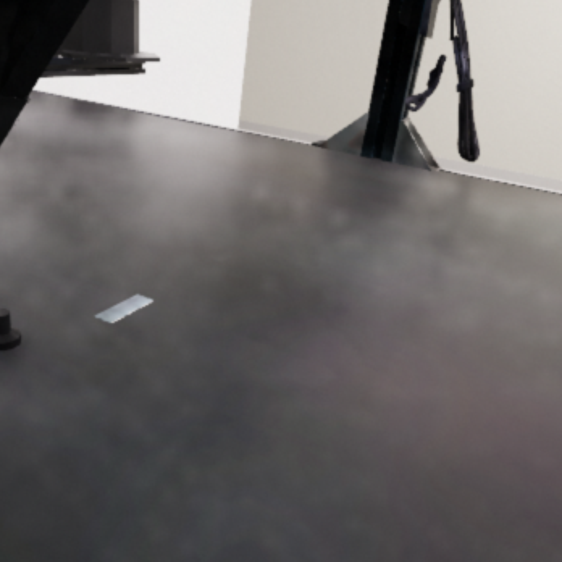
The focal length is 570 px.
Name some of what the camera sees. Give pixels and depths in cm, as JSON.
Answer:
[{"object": "flanged peg", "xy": [2, 320], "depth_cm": 12.5}]

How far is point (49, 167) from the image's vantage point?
0.905ft

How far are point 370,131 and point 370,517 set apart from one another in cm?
31.7

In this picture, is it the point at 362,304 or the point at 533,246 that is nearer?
the point at 362,304

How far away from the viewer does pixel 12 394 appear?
112mm

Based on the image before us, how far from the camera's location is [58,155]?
29.9 cm

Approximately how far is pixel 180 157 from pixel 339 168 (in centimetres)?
9.5

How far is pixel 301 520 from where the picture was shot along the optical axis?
9.6cm

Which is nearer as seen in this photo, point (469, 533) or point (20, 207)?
point (469, 533)

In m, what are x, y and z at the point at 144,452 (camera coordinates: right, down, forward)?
(-0.026, 0.032, 0.104)

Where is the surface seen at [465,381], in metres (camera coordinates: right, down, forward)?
(0.044, 0.025, 0.145)

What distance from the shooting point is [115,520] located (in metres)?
0.089

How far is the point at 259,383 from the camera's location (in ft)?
0.428

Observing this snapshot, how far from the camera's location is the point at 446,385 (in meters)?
0.142

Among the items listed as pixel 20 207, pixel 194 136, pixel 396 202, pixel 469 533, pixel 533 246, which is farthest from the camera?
pixel 194 136

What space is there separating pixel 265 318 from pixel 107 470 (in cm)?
7.1

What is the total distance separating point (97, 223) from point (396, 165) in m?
0.223

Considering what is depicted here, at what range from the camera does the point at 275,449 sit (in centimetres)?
11.1
